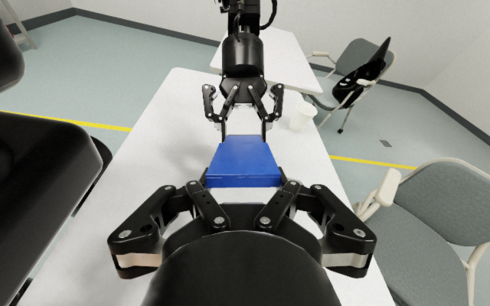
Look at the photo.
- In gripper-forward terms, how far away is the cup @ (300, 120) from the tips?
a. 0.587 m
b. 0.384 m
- b.
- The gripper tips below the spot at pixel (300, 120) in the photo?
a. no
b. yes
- b.
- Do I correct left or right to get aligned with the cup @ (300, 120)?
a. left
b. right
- b.
